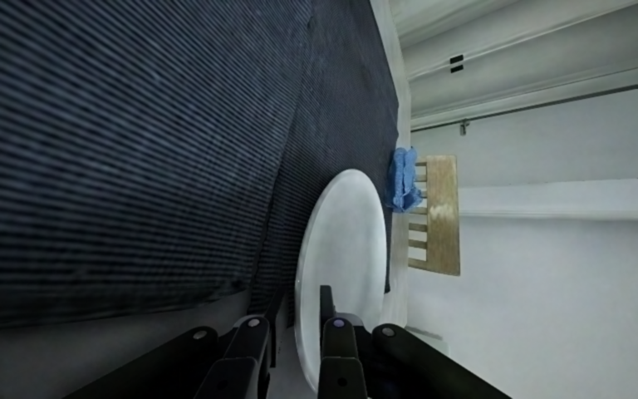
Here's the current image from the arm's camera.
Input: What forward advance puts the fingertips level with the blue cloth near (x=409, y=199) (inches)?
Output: 8.1 in
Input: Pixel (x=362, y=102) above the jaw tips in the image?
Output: yes
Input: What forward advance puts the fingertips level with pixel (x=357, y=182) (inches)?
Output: 3.2 in
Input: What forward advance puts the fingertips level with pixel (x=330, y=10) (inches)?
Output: 2.9 in
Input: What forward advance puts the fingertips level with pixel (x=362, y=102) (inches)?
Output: 5.8 in
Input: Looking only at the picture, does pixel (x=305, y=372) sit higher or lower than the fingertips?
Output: lower
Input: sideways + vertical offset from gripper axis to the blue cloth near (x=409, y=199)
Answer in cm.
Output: right by 16.3 cm; up by 7.1 cm
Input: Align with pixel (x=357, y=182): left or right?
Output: right
